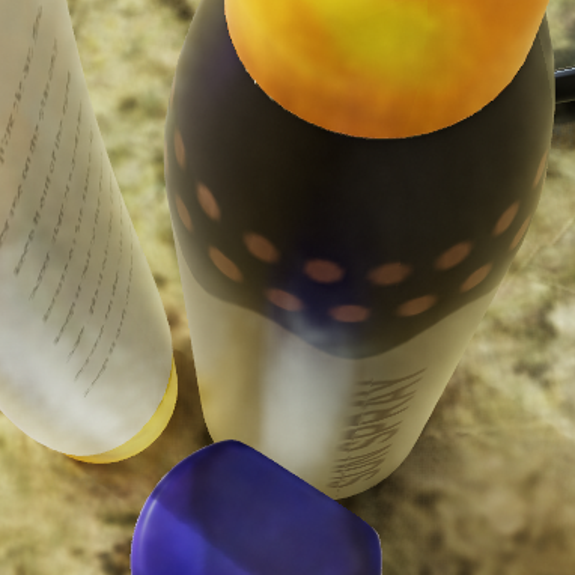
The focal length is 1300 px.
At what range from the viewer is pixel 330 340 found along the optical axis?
178 mm

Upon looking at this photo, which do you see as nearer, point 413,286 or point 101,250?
point 413,286

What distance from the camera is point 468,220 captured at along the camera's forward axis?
155 millimetres

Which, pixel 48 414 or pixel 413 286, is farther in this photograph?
pixel 48 414

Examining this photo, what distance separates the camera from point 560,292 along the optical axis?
0.32m

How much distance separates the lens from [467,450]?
0.30 metres

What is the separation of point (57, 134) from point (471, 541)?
153 mm

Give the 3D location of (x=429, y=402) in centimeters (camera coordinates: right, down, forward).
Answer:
(2.6, 2.1, 23.8)

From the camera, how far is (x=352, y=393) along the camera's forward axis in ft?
0.67

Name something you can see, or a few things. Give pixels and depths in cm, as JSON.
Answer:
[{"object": "bottle", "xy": [363, 294], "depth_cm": 16.3}]

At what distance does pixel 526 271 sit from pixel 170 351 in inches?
3.66

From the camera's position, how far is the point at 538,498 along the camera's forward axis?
0.979ft

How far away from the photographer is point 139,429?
0.27 meters

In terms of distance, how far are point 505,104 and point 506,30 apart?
18mm

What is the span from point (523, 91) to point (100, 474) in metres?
0.18

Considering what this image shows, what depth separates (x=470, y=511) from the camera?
29.7 centimetres

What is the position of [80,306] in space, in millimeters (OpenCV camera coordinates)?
(-34, 3, 211)

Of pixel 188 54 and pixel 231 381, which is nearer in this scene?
pixel 188 54
